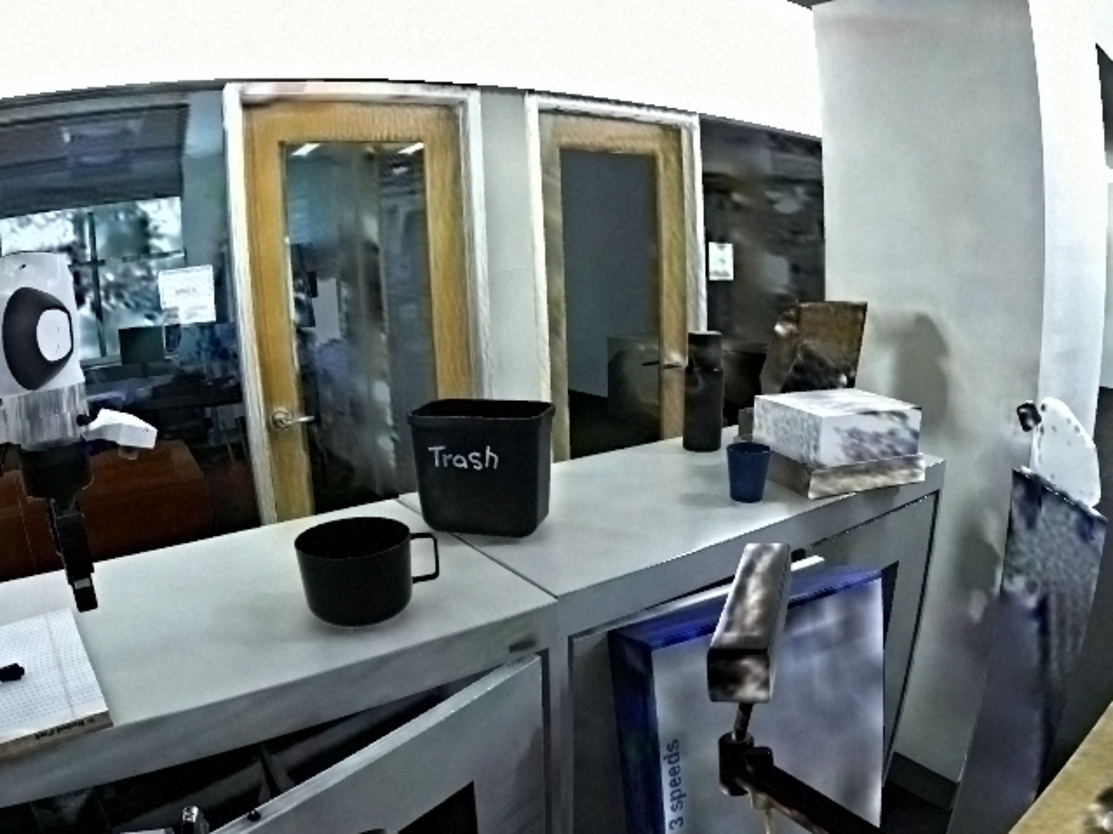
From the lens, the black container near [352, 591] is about 74 cm away.
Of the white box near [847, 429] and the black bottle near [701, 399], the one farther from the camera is the black bottle.
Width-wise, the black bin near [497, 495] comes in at 18 cm.
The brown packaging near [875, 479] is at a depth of 106 cm.
